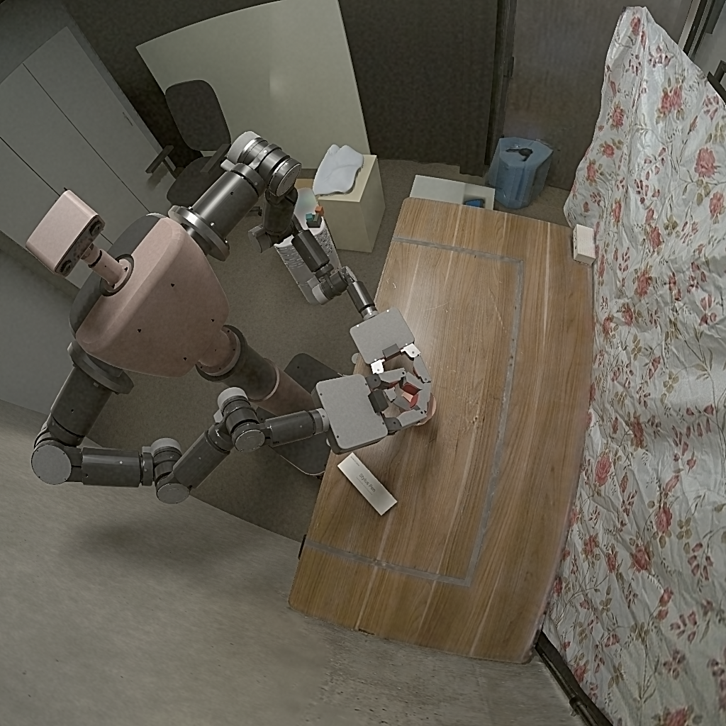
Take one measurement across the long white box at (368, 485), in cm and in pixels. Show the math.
True size ~ 18.8 cm
Edges: (344, 459), (389, 508)
Apparent size = sqrt((389 - 344)**2 + (508 - 459)**2) = 67 px
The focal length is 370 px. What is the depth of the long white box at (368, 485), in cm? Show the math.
Depth = focal length * true size / apparent size = 370 * 18.8 / 67 = 103.8 cm
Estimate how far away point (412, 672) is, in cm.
69.3
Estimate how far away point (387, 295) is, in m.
1.21
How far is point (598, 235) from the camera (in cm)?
106.9
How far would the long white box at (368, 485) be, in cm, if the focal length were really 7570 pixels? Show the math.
Depth = focal length * true size / apparent size = 7570 * 18.8 / 67 = 2124.1 cm
